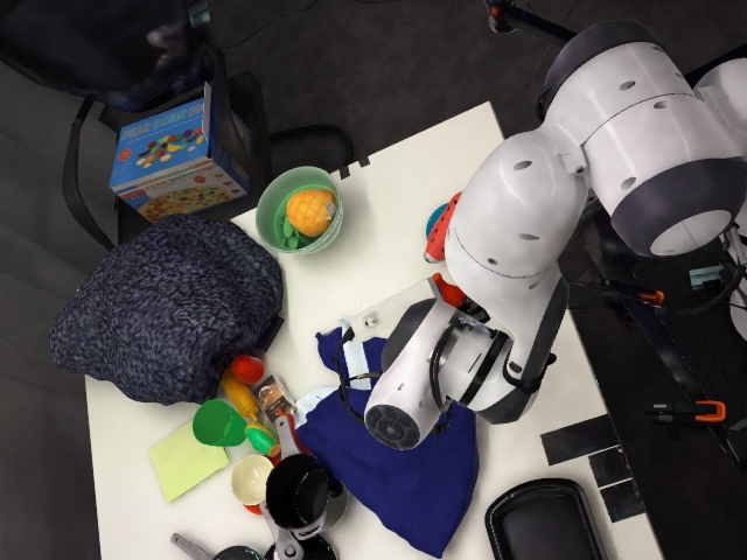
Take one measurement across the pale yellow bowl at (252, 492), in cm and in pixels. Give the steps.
Actual size ≈ 8.1 cm
Edge pixels: (244, 503), (256, 455)
Size in the image = √((256 - 244)² + (503 - 455)²) = 49 px
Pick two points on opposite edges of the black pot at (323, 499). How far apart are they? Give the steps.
Actual size ≈ 11.2 cm
Edge pixels: (266, 504), (319, 459)
Size in the image = √((319 - 266)² + (504 - 459)²) = 70 px
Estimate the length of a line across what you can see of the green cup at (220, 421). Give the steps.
Actual size ≈ 8.0 cm
Edge pixels: (220, 400), (220, 446)
Size in the image = 446 - 400 = 46 px
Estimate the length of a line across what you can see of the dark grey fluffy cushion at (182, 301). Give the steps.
Actual size ≈ 36.4 cm
Edge pixels: (115, 385), (241, 228)
Size in the image = √((241 - 115)² + (385 - 228)²) = 201 px
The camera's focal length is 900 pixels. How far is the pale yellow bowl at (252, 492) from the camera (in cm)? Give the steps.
Distance from the camera = focal length · actual size / size in the image = 900 · 8.1 / 49 = 148.8 cm
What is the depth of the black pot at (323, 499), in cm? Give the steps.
Distance from the camera = focal length · actual size / size in the image = 900 · 11.2 / 70 = 144.0 cm
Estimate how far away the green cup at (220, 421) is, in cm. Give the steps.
Distance from the camera = focal length · actual size / size in the image = 900 · 8.0 / 46 = 156.5 cm
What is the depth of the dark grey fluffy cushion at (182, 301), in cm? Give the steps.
Distance from the camera = focal length · actual size / size in the image = 900 · 36.4 / 201 = 163.0 cm
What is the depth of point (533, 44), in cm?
256.0
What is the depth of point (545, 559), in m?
1.298
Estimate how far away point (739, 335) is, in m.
1.338
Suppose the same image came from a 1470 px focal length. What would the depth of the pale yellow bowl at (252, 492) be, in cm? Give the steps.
Distance from the camera = focal length · actual size / size in the image = 1470 · 8.1 / 49 = 243.0 cm
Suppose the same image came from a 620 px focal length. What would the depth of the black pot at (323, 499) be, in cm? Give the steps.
Distance from the camera = focal length · actual size / size in the image = 620 · 11.2 / 70 = 99.2 cm
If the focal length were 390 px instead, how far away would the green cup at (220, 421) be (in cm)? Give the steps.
Distance from the camera = focal length · actual size / size in the image = 390 · 8.0 / 46 = 67.8 cm
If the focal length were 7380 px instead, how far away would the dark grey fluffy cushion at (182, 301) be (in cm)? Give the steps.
Distance from the camera = focal length · actual size / size in the image = 7380 · 36.4 / 201 = 1336.5 cm
